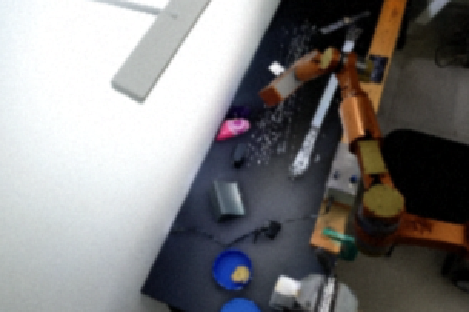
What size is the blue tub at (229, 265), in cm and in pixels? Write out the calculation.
Real span ≈ 8.8 cm
Edges: (232, 248), (232, 288)
Span in the image = 288 - 248 = 40 px
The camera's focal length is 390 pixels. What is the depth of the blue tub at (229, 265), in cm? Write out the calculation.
Distance = focal length * real span / span in the image = 390 * 8.8 / 40 = 85.8 cm
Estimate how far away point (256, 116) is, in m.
1.132
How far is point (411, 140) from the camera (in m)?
1.412
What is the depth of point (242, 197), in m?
0.993
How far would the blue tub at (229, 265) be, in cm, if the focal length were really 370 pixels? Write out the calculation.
Distance = focal length * real span / span in the image = 370 * 8.8 / 40 = 81.4 cm
